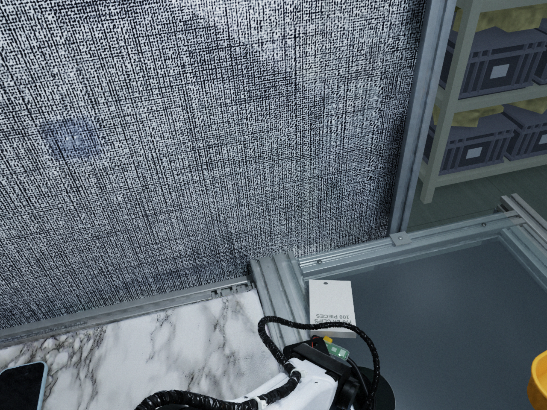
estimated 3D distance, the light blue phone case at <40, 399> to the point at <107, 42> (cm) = 53.6
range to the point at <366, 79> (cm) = 66.0
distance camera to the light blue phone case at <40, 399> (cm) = 65.5
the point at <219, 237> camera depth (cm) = 80.0
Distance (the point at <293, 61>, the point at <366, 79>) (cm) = 12.6
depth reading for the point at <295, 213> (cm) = 80.8
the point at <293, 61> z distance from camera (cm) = 61.1
